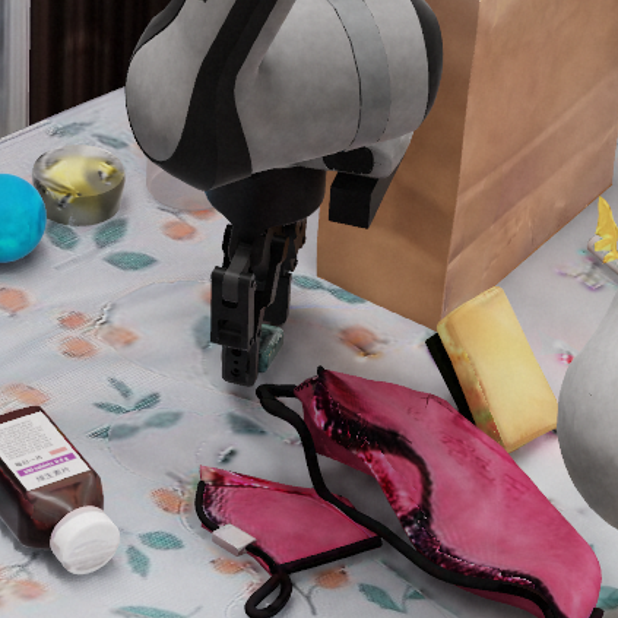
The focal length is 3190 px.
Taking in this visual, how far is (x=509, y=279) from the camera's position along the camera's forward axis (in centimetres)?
213.2

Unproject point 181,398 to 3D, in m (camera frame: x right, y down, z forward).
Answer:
(-0.080, 0.056, 2.010)

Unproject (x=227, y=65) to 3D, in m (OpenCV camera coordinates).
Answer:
(-0.044, -0.131, 1.711)

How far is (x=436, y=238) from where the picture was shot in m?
2.05

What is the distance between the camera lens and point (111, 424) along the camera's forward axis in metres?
1.99

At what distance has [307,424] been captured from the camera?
1.93 meters

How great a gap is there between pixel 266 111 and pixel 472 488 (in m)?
0.28

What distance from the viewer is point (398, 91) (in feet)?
5.87

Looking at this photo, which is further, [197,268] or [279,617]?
[197,268]

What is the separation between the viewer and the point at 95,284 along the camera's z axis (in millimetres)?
2102

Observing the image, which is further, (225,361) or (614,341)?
(225,361)

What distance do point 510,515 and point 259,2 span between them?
0.38 metres

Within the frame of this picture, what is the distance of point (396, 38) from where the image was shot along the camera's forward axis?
1.79 metres

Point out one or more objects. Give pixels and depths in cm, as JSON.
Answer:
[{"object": "brown bottle", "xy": [32, 504], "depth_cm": 186.2}, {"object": "yellow sponge", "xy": [485, 326], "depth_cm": 197.1}, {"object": "blue ball", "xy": [8, 233], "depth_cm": 208.0}, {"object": "small round container", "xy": [91, 176], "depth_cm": 215.5}, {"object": "pink cloth", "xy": [434, 469], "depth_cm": 189.4}]

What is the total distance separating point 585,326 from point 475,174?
0.466 ft

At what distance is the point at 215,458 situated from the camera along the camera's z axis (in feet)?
6.45

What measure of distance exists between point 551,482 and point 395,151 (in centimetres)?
23.4
